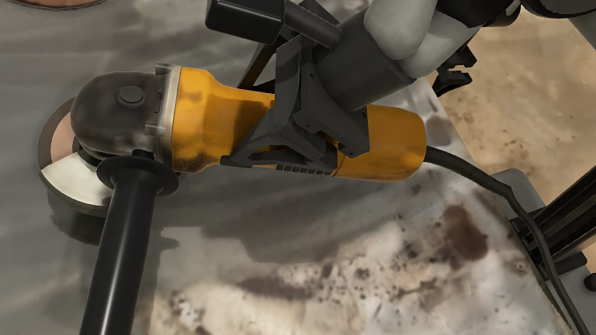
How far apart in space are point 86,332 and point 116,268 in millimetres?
41

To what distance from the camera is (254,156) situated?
1.288ft

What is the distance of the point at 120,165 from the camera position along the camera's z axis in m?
0.36

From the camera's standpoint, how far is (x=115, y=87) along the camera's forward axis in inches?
15.16

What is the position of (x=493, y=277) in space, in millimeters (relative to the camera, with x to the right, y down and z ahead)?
(173, 97, 460)

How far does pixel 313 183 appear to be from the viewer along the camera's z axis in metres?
0.49

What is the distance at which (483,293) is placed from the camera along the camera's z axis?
1.483ft

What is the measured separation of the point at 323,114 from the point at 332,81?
0.02 m

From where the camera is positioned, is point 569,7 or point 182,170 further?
point 182,170

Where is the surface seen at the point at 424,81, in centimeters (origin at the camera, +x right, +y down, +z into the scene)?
(13.7, -9.4, 56.4)

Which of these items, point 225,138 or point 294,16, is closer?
point 294,16

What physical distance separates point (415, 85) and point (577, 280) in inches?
38.33

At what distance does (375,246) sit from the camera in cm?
46.5

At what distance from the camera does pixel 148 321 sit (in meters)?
0.42

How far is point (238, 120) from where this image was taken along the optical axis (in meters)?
0.39

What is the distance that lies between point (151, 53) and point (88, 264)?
0.23m

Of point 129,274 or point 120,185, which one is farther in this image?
point 120,185
